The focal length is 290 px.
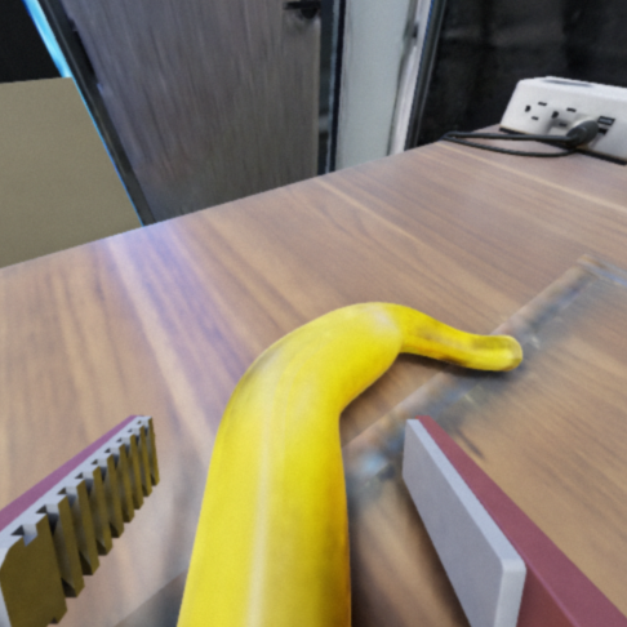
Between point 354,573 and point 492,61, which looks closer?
point 354,573

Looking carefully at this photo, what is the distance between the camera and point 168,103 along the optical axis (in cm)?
115.0

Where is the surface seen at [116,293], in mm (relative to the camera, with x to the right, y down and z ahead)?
(-113, -10, 163)

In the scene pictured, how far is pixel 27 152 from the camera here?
0.932 meters

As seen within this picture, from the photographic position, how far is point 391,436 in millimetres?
109

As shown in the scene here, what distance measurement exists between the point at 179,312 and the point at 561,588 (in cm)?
16.1

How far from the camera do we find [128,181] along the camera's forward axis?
1189 mm

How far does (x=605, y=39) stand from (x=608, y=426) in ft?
1.474

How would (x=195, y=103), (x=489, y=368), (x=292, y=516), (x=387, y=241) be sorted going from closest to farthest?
(x=292, y=516) < (x=489, y=368) < (x=387, y=241) < (x=195, y=103)

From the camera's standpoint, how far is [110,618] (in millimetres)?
72

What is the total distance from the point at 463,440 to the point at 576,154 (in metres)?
0.378

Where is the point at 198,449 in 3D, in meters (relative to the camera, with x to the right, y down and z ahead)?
(-0.044, 0.052, 0.104)

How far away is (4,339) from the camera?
13.8 cm

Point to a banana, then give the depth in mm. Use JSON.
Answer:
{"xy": [259, 494], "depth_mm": 63}

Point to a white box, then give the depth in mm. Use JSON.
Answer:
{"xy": [561, 106], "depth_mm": 324}

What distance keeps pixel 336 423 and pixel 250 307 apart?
0.089m

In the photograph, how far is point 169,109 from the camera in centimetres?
116.1

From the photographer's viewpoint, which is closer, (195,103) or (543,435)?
(543,435)

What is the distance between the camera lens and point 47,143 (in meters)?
0.948
